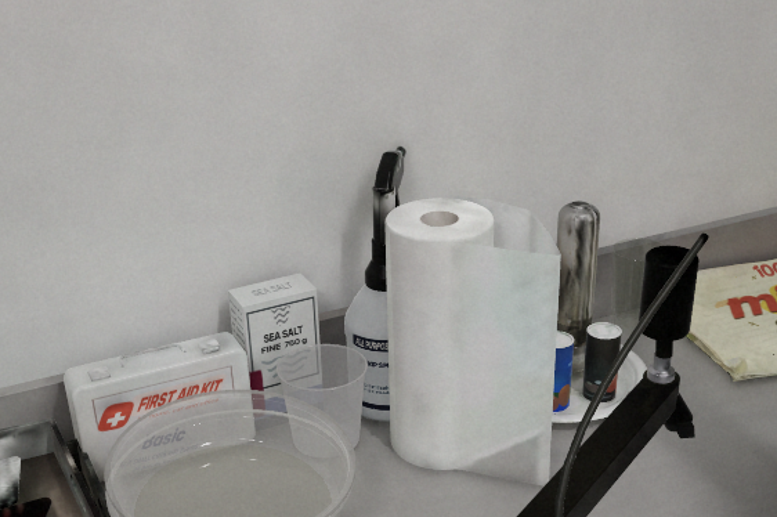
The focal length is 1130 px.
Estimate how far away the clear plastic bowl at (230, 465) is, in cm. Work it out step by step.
Real size: about 24.8 cm
Edge pixels: (106, 488), (352, 488)
Apparent size = 352 - 106 = 246 px
Depth = focal length * real size / apparent size = 1130 * 24.8 / 246 = 113.9 cm
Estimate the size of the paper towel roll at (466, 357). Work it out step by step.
Real size: about 30.2 cm
Edge pixels: (460, 469), (475, 197)
Apparent size = sqrt((475 - 460)^2 + (469 - 197)^2) = 272 px
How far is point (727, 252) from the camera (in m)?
1.601
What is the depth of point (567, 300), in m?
1.388
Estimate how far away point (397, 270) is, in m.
1.172
